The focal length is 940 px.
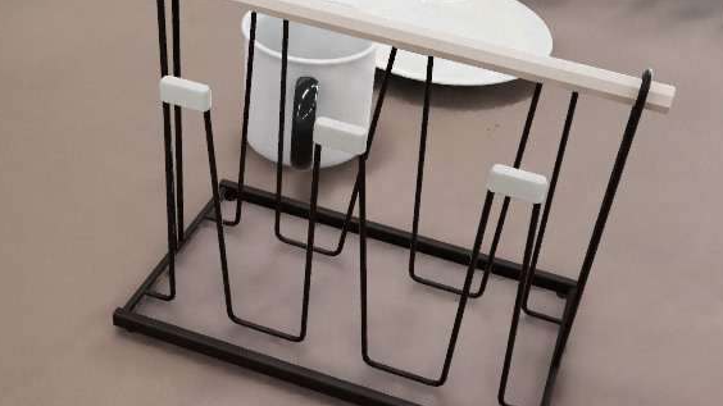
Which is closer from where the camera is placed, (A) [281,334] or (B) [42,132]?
(A) [281,334]

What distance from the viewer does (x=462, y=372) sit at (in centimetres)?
49.5

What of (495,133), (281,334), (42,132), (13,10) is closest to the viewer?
(281,334)

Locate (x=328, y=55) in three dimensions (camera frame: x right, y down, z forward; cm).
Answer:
(-2.3, -10.5, 66.7)

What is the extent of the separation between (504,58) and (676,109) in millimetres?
385

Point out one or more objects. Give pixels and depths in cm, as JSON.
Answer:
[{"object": "black cup rack", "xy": [395, 297], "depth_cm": 53.5}]

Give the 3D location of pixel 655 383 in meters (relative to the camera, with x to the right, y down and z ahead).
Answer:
(0.159, 0.098, 0.506)

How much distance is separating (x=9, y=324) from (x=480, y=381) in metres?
0.250

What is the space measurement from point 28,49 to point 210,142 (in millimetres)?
363

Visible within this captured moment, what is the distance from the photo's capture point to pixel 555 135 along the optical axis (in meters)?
0.694

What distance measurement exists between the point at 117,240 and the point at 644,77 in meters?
0.321

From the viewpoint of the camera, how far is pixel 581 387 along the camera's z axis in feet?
1.637

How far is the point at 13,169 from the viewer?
602 mm

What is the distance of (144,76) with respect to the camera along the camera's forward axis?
0.706 metres

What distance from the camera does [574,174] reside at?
656mm

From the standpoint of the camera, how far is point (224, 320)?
0.509 m

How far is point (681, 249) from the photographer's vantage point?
0.600 m

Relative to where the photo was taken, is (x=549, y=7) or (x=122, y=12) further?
(x=549, y=7)
